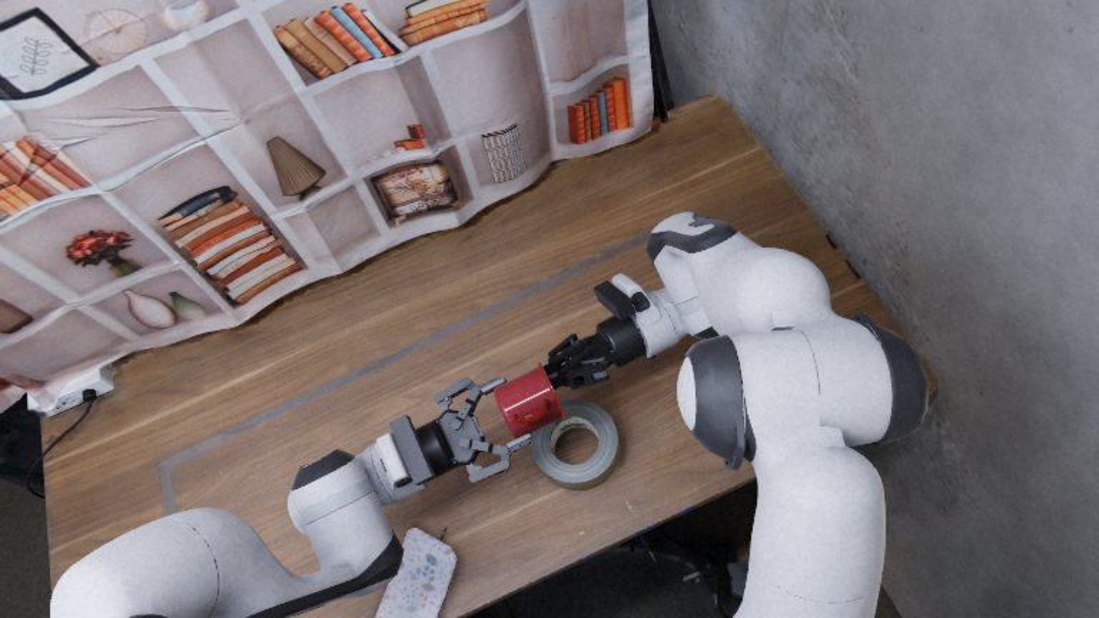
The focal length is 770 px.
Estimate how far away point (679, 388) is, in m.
0.700
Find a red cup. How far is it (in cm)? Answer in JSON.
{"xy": [517, 401], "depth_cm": 106.1}
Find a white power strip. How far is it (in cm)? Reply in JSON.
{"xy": [82, 391], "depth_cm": 143.2}
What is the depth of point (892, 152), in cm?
110.1
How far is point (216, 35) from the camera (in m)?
1.010
